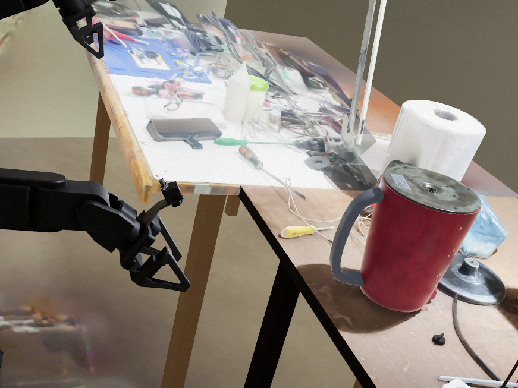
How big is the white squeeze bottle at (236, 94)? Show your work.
True size ≈ 15.4 cm
Opposite edges: (232, 121), (243, 61)
Size in the image = √((243 - 232)² + (121 - 61)²) = 61 px
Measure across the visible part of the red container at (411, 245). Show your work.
True size ≈ 18.4 cm
Opposite edges: (344, 211), (448, 265)
Size in the image = √((448 - 344)² + (265 - 211)²) = 117 px
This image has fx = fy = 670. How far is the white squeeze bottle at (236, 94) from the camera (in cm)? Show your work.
Distance = focal length × true size / size in the image = 670 × 15.4 / 61 = 169.1 cm
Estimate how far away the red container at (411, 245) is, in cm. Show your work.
Distance = focal length × true size / size in the image = 670 × 18.4 / 117 = 105.4 cm
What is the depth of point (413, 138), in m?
1.368
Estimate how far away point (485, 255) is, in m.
1.334
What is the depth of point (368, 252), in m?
1.096
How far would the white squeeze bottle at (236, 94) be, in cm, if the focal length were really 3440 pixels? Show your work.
Distance = focal length × true size / size in the image = 3440 × 15.4 / 61 = 868.5 cm
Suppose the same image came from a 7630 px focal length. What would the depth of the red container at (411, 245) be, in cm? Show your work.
Distance = focal length × true size / size in the image = 7630 × 18.4 / 117 = 1199.9 cm
